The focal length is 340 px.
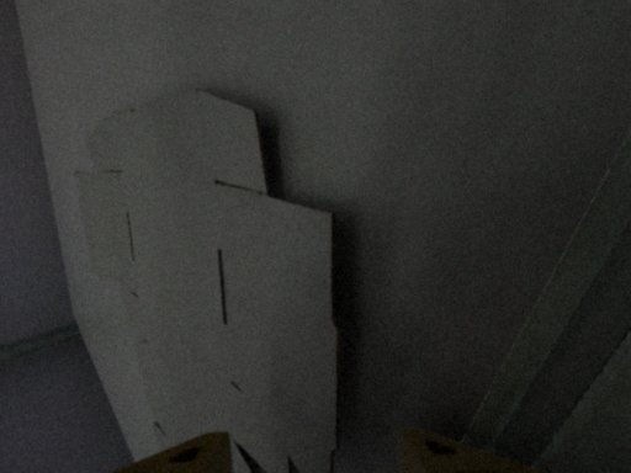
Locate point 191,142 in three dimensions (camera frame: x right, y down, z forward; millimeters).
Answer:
(-56, -42, 154)

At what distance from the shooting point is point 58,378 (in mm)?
673

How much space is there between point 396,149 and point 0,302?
2.820ft

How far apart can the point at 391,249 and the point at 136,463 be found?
0.07 meters

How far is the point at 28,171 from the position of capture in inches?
23.77

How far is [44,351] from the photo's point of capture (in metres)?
0.72

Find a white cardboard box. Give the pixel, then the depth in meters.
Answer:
(264,361), 0.138 meters

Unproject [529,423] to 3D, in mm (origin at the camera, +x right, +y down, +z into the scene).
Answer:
(51, 44, 81)

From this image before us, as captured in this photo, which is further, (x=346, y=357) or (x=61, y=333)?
(x=61, y=333)

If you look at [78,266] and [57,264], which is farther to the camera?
[57,264]

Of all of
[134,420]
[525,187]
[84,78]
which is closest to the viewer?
[525,187]

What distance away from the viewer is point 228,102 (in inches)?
4.58

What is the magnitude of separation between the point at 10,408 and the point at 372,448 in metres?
0.78

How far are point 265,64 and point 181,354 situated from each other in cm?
18.6

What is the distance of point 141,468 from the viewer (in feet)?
0.22

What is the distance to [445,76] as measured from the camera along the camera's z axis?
0.237 feet

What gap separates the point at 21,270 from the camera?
65.9cm

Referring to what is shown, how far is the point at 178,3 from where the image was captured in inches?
5.83
